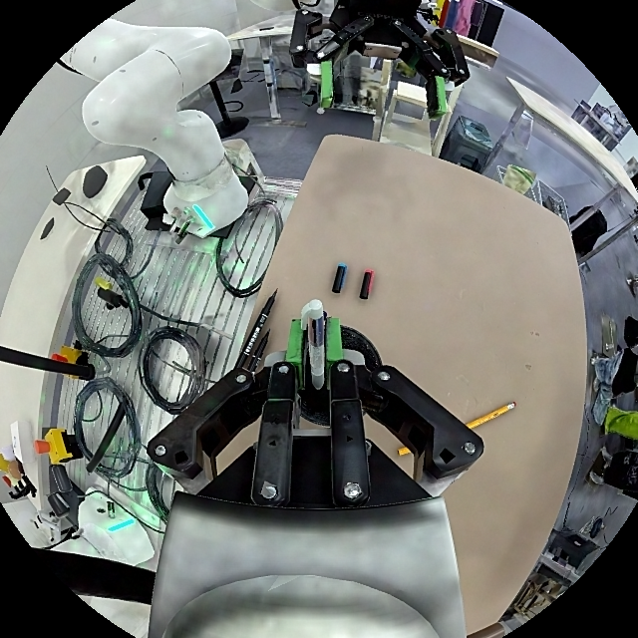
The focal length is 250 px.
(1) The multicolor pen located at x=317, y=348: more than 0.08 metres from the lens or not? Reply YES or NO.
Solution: YES
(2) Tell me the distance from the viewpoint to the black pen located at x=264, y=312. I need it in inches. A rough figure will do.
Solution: roughly 12 inches
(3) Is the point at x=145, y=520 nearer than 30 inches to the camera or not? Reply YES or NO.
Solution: YES
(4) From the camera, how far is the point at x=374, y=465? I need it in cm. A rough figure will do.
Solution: roughly 8 centimetres
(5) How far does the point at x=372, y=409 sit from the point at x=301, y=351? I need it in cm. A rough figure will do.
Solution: roughly 4 centimetres
